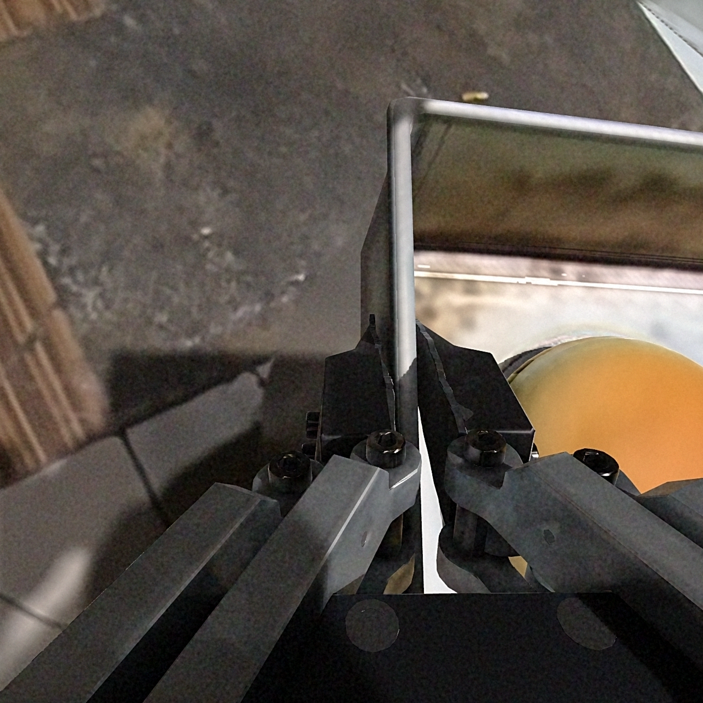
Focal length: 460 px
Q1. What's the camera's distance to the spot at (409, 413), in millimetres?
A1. 92 millimetres

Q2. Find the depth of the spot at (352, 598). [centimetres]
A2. 4.5 centimetres

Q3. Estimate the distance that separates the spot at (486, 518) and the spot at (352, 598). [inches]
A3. 1.0 inches

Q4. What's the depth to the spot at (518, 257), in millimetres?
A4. 183 millimetres

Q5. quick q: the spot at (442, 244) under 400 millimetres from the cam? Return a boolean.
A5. true

